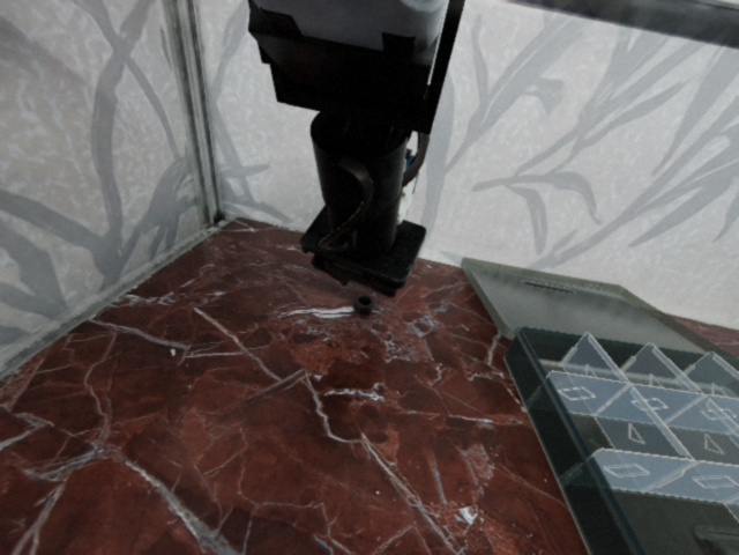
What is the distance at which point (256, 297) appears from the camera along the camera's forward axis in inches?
13.72

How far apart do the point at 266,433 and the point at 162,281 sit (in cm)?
23.6

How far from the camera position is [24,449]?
7.50 inches

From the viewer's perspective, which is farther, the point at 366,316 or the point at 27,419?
the point at 366,316

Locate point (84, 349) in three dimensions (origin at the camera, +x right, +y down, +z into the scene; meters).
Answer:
(-0.254, 0.064, 0.255)

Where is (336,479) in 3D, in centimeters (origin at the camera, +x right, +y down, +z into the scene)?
(-2.4, 14.6, 20.7)

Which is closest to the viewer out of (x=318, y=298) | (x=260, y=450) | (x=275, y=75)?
(x=275, y=75)

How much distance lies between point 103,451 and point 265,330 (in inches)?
5.78

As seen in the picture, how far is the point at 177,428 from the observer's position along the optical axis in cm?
21.7

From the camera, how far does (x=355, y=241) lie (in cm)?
22.2

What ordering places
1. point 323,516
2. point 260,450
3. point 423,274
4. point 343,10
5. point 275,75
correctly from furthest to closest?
1. point 423,274
2. point 260,450
3. point 323,516
4. point 275,75
5. point 343,10

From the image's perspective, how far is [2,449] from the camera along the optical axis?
18.9 cm

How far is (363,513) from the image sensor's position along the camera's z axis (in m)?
0.19

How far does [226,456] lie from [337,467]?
8.1cm

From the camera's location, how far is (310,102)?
0.491 feet

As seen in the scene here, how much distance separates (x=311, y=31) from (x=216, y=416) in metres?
0.26

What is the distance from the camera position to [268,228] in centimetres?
49.4

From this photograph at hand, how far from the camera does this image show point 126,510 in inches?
6.88

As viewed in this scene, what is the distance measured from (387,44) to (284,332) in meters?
0.28

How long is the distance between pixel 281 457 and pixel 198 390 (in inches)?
3.69

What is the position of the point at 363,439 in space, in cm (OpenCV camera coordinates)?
(-0.5, 13.2, 23.3)

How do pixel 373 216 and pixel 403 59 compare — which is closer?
pixel 403 59

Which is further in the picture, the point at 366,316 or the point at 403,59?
the point at 366,316
